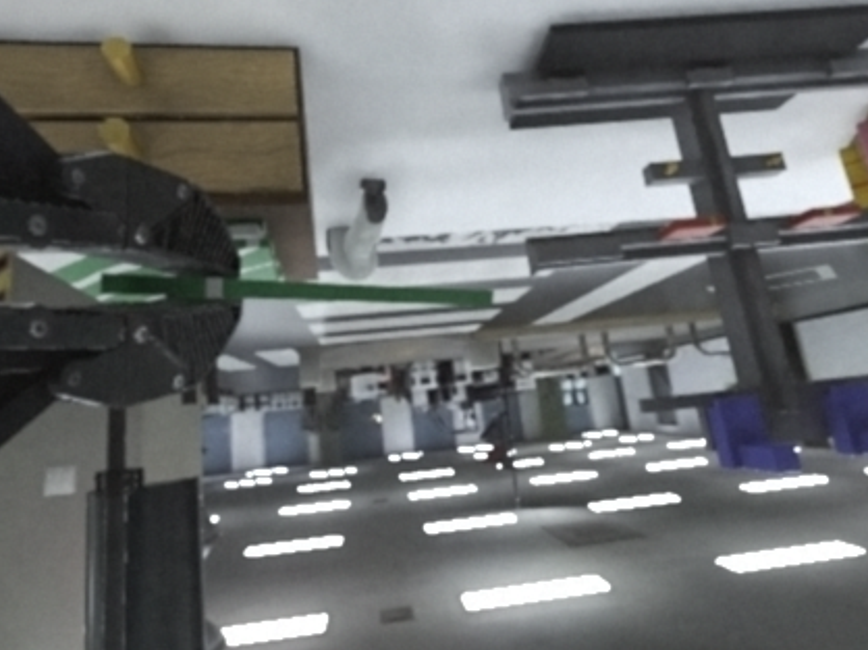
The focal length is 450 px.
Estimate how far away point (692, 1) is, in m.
0.319
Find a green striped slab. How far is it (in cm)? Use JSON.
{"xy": [393, 293], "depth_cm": 18.4}
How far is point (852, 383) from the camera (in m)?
0.321
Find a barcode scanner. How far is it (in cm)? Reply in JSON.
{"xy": [364, 233], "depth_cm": 52.9}
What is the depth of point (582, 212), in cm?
68.3
